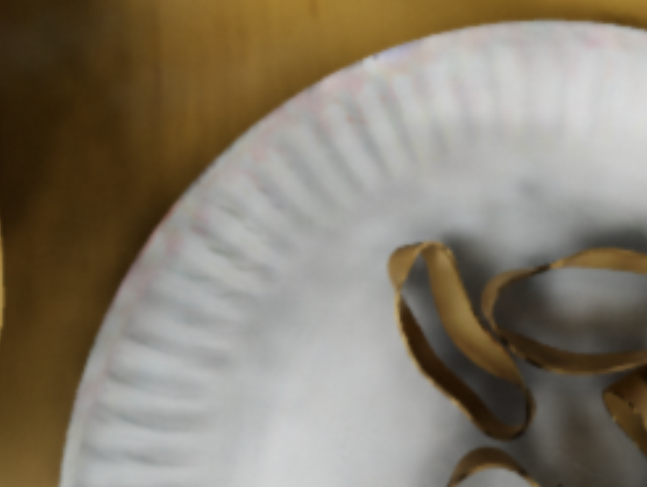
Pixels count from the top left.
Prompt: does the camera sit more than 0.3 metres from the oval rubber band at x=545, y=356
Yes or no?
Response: no

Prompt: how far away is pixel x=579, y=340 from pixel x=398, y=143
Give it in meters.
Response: approximately 0.066 metres

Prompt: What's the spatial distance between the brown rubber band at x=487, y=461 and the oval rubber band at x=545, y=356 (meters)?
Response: approximately 0.027 metres

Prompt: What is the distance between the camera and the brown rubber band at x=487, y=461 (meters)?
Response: approximately 0.180 metres

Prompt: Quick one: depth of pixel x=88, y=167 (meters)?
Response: approximately 0.217 metres

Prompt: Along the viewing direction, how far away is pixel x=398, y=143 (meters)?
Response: approximately 0.199 metres

